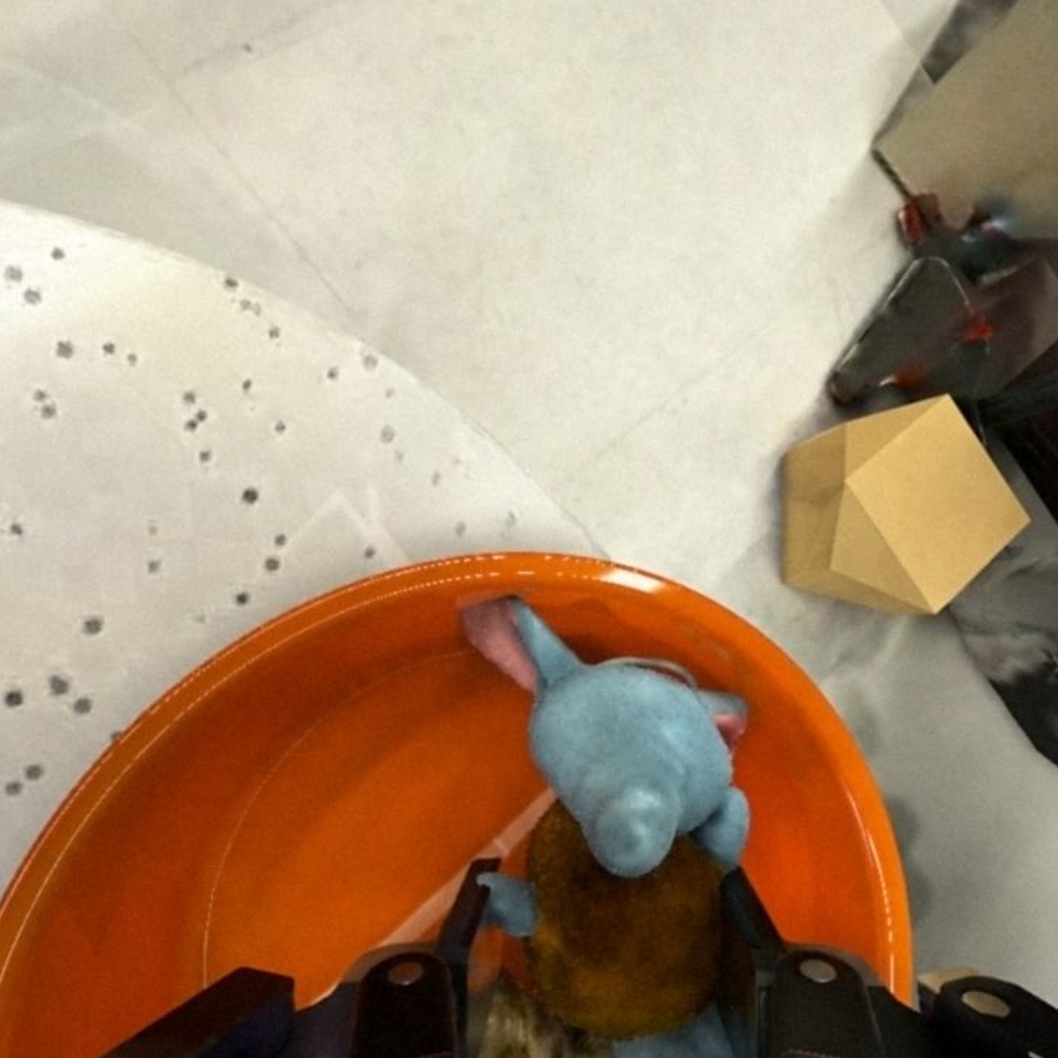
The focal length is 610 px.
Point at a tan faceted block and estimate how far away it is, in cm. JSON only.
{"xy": [902, 548], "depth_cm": 65.3}
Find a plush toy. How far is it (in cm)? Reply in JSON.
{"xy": [631, 897], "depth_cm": 10.5}
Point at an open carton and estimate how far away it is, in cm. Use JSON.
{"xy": [1005, 114], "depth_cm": 76.1}
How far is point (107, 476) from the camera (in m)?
0.13
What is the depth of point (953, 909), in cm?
83.0
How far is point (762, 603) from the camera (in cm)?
79.9
